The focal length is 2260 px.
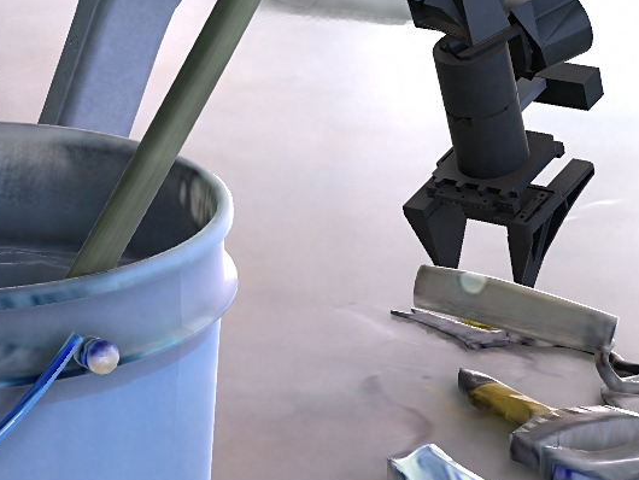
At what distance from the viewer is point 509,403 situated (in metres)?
1.605

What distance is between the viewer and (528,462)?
153.3 cm

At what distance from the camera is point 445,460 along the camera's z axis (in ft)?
4.885

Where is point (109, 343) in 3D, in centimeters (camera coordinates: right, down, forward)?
(-8.9, 4.4, 96.0)

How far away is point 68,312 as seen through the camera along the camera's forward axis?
966mm

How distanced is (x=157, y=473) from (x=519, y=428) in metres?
0.550

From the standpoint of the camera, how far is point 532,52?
171.4 centimetres

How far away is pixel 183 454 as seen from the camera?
3.449 ft

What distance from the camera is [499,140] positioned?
67.62 inches

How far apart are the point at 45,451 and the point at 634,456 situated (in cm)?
65.1

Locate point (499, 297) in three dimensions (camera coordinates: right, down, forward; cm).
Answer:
(13.1, 4.1, 164.2)

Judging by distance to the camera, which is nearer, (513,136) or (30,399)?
(30,399)

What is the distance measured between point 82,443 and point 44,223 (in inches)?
9.61

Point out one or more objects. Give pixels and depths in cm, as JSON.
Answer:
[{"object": "stirring stick", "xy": [170, 134], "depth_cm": 91.7}, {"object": "paint brush", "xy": [590, 454], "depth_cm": 154.0}]

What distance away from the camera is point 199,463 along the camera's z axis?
1.074 m

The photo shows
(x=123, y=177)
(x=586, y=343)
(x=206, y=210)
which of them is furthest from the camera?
(x=586, y=343)

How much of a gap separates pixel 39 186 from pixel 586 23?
0.639 meters

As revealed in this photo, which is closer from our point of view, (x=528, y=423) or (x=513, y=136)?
(x=528, y=423)
